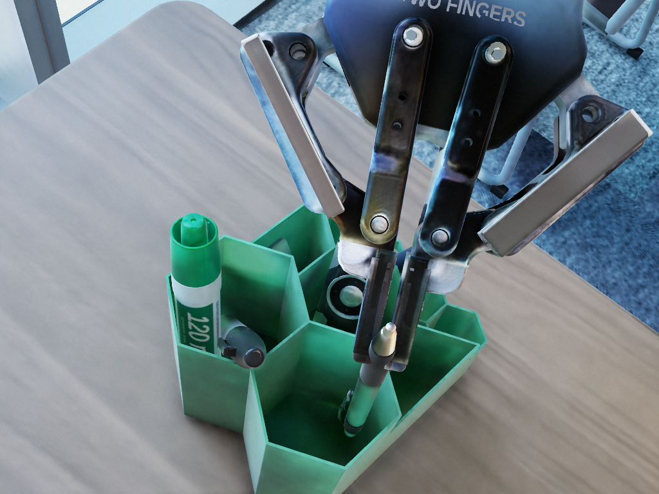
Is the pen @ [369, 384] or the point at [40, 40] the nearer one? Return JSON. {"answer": "pen @ [369, 384]"}
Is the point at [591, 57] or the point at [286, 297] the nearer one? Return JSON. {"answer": "point at [286, 297]"}
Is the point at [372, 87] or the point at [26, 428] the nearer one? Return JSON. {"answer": "point at [372, 87]"}
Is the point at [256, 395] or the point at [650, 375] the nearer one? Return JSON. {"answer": "point at [256, 395]"}
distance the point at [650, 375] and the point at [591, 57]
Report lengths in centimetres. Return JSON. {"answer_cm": 131}
